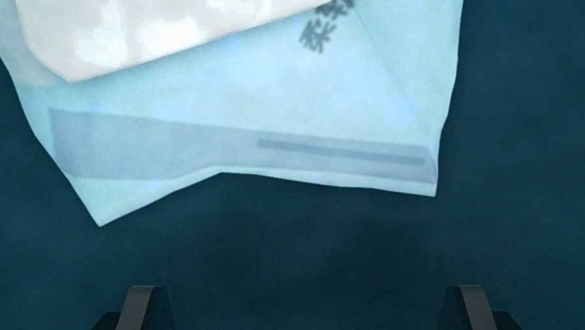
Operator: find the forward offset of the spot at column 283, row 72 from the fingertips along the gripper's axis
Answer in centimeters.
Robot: 3.3
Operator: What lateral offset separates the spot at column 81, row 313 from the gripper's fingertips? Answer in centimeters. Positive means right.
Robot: -7.3
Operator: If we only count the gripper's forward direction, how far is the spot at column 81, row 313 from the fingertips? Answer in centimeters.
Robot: 3.0
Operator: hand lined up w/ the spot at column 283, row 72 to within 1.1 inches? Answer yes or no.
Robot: No
